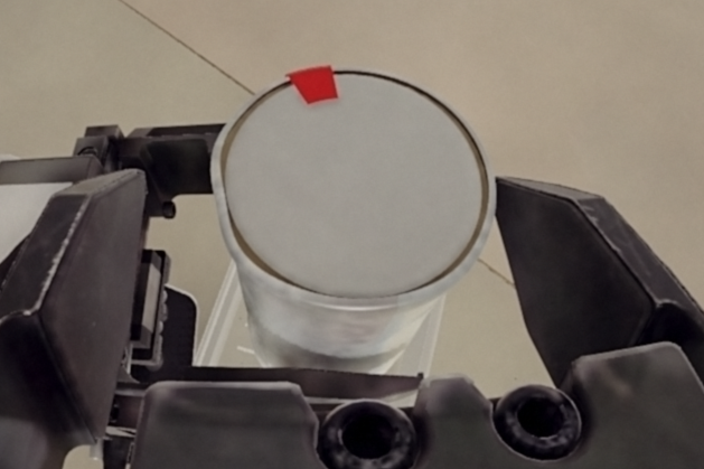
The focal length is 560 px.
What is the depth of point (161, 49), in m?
0.375
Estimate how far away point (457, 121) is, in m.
0.106
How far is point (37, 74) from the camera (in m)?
0.367
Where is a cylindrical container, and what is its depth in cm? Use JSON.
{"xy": [321, 232], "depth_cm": 9.2}
